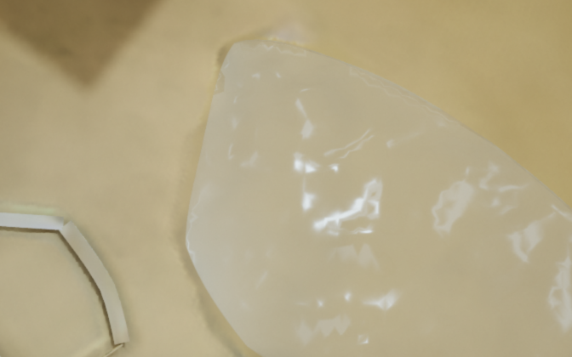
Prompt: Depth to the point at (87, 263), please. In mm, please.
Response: 1001

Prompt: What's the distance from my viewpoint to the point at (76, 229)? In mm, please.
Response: 1002

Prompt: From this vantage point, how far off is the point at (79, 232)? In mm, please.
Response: 1002

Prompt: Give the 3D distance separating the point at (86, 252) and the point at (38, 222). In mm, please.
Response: 40

